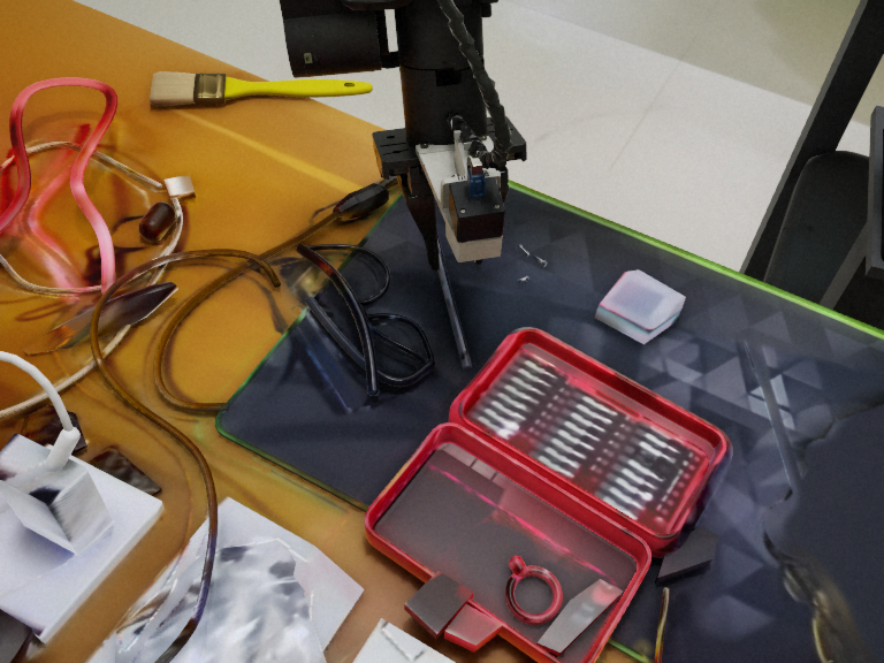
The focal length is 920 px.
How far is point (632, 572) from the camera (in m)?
0.568
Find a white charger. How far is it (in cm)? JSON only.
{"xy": [73, 504], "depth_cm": 51.3}
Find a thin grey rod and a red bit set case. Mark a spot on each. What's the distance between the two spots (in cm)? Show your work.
Thin grey rod: pixel (457, 326), depth ≈ 67.8 cm
Red bit set case: pixel (587, 452), depth ≈ 61.0 cm
Difference across the image ≈ 12.0 cm
Depth difference = 67.8 − 61.0 = 6.8 cm
Total distance = √(difference across the image² + depth difference²) = √(12.0² + 6.8²) = 13.8 cm
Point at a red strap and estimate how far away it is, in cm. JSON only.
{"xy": [101, 233], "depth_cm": 69.5}
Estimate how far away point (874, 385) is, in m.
0.668
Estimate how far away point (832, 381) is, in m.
0.668
